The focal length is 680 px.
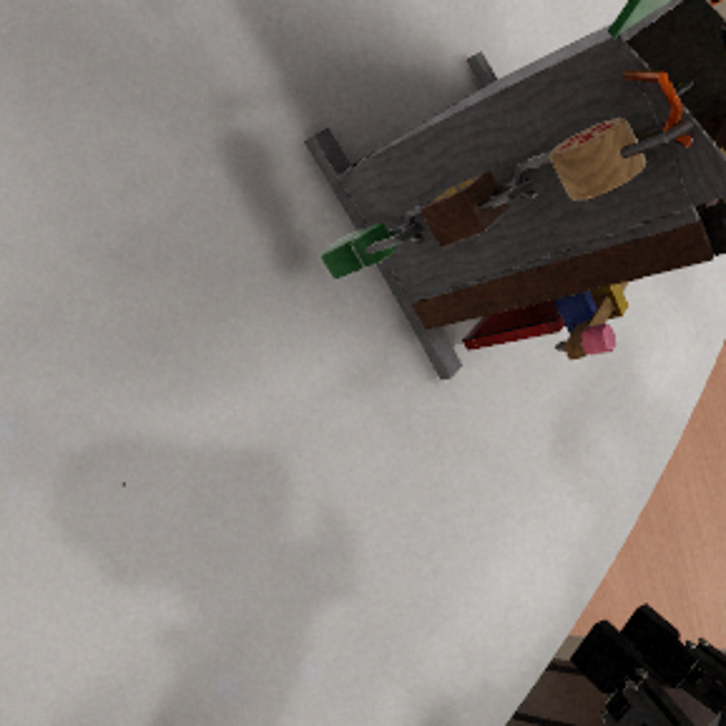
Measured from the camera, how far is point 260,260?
329 millimetres

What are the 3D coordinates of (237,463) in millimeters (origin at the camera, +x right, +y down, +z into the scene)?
(-57, 46, 305)

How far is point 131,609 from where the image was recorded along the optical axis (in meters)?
0.26

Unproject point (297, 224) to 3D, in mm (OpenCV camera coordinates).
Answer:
(-33, -72, 348)

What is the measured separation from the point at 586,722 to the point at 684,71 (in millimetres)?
625

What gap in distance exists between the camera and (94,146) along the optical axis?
0.28m

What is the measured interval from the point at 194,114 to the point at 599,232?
0.657ft

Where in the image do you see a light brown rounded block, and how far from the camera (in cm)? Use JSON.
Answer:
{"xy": [576, 164], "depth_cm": 21.0}

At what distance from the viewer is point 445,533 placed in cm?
39.1

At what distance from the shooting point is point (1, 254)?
0.798 ft

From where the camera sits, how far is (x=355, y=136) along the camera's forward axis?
1.271ft

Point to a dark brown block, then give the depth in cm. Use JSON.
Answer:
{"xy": [458, 204], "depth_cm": 25.0}

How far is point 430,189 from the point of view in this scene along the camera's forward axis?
0.33 m

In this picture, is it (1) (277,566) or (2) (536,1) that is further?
(2) (536,1)

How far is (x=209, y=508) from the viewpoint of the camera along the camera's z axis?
0.29m

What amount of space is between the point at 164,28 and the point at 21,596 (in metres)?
0.28

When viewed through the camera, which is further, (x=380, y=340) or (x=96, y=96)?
(x=380, y=340)

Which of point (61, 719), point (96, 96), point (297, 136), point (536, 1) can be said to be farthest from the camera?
point (536, 1)

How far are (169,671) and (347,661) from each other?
0.333 ft
